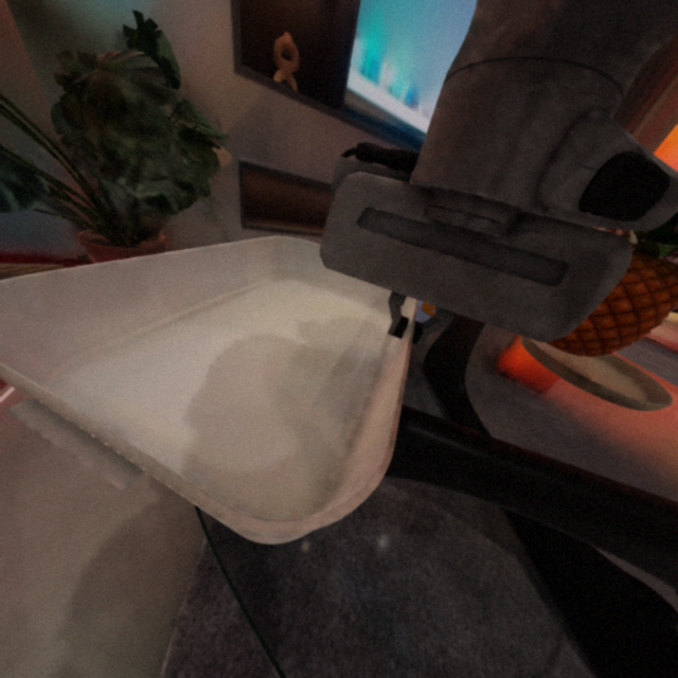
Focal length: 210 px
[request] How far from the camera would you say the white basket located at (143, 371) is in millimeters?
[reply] 185 mm
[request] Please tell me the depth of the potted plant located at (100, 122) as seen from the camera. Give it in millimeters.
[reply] 400 mm
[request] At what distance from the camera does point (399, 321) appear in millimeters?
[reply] 205 mm
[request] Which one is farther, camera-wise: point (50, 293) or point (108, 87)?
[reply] Point (108, 87)
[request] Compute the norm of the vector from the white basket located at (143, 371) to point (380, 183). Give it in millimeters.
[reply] 244 mm
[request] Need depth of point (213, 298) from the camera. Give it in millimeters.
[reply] 283 mm
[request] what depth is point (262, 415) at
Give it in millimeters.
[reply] 175 mm
